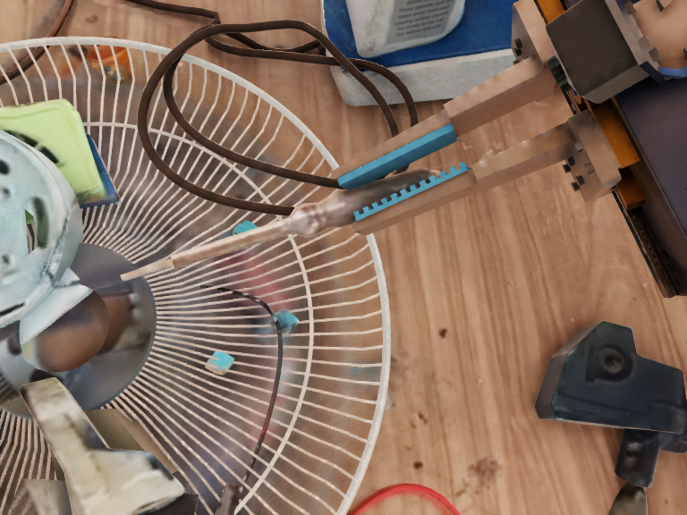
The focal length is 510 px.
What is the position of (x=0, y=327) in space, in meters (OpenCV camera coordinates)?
(-0.173, 0.035, 0.259)

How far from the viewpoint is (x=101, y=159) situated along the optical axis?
0.305m

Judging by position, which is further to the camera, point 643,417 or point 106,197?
point 106,197

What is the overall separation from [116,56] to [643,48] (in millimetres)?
295

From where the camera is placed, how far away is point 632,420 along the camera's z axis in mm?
270

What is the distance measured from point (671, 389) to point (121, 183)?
0.332m

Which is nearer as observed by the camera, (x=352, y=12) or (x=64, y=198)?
(x=64, y=198)

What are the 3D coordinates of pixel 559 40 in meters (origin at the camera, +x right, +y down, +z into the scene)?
(0.061, -0.061, 0.146)

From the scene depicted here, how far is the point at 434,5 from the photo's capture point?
29.4cm

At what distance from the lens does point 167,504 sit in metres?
0.230

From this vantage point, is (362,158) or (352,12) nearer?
(362,158)

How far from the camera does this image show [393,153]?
0.198 metres

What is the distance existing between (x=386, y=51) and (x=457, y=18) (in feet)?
0.156

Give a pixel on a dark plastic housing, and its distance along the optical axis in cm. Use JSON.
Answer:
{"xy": [648, 408], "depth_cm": 27.3}

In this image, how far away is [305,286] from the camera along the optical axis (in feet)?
0.960

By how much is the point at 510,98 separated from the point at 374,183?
0.061 m

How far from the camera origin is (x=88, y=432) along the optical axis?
223 mm

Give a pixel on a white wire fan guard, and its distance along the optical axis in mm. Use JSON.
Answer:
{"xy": [106, 269], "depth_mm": 274}

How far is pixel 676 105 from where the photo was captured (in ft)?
0.520
